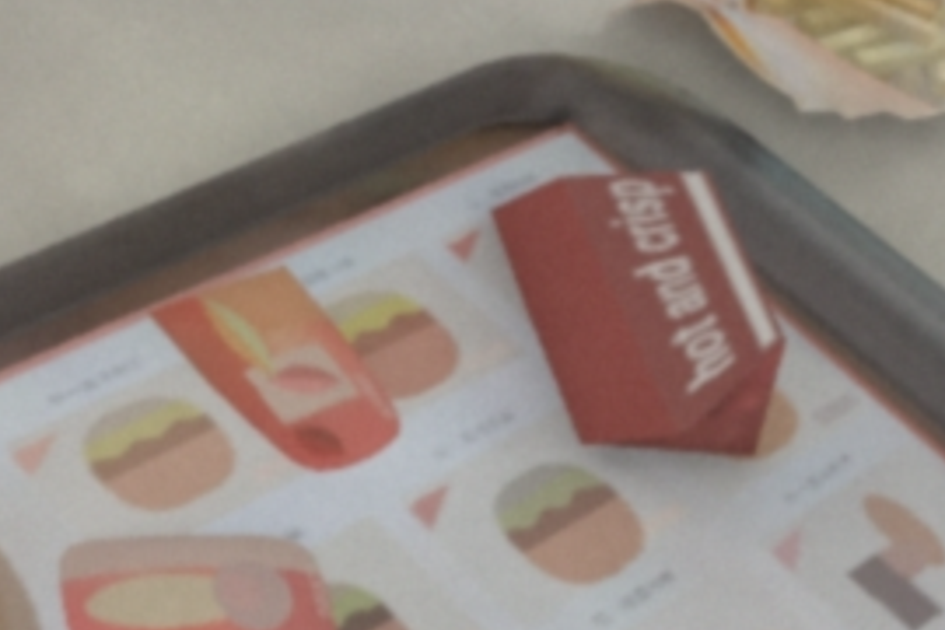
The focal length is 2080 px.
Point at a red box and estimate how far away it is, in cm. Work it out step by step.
Pixel: (638, 309)
Edge pixels: (594, 175), (708, 454)
Size in pixels = sqrt((708 - 594)^2 + (454 - 175)^2) = 301 px
True size ≈ 9.3 cm
Distance = focal length * true size / size in pixels = 2080 * 9.3 / 301 = 64.3 cm
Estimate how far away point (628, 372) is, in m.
0.604
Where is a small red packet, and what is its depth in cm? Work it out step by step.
Pixel: (215, 614)
Edge pixels: (63, 596), (329, 596)
Size in pixels = 329 - 63 = 266 px
True size ≈ 7.2 cm
Distance = focal length * true size / size in pixels = 2080 * 7.2 / 266 = 56.3 cm
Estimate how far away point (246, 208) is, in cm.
65.9
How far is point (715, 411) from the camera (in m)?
0.606
